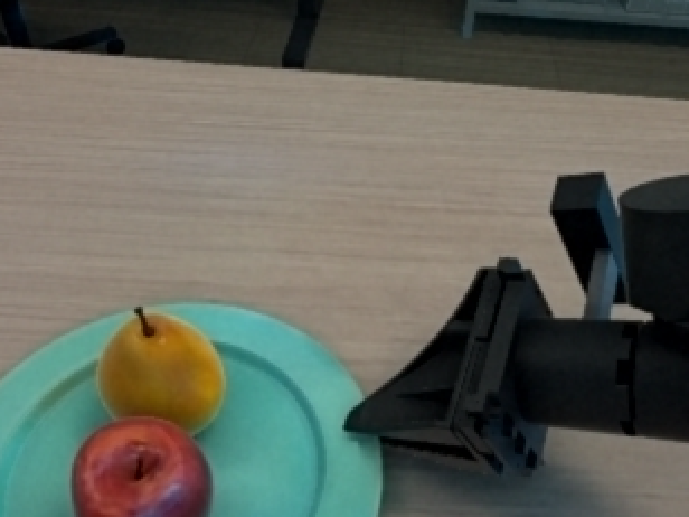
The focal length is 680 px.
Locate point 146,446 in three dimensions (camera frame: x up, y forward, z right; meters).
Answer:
(-0.086, 0.307, -0.090)

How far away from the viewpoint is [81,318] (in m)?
0.470

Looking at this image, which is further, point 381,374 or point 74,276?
point 74,276

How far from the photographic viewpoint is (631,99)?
0.714 m

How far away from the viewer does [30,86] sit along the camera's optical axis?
69.7cm

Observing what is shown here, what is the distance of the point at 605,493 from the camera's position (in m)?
0.384

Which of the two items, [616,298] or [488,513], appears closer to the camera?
[488,513]

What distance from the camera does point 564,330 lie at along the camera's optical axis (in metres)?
0.333

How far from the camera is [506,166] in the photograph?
61.8cm

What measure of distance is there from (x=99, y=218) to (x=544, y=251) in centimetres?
35.6

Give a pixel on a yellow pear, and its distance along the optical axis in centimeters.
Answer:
(173, 359), 34.8 centimeters

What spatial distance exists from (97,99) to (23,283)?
0.845 feet

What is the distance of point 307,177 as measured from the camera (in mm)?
597

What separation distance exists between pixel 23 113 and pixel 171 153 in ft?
0.536

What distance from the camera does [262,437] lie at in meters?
0.395

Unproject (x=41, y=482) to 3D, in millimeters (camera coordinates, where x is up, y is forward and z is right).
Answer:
(-124, 373, -168)

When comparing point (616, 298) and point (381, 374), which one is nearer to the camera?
point (616, 298)

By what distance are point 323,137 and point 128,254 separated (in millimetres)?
221
